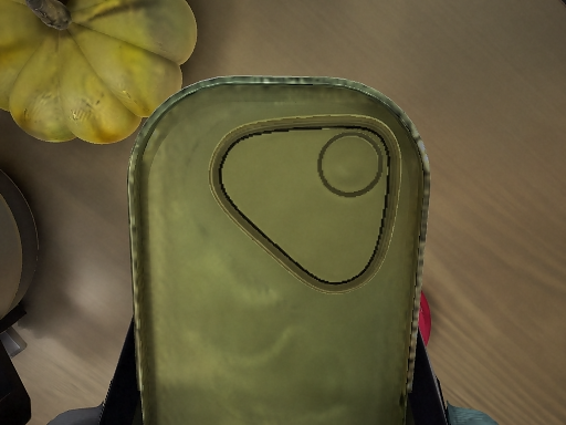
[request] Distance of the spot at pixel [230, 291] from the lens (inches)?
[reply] 3.9 inches
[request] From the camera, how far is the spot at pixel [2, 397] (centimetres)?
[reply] 29.6 centimetres
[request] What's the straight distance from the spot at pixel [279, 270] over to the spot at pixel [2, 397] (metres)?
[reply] 0.277 metres
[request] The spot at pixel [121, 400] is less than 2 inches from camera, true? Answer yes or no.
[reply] No
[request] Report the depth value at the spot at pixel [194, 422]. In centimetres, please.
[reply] 10.7 centimetres
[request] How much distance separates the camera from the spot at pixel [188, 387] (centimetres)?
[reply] 10.5 centimetres
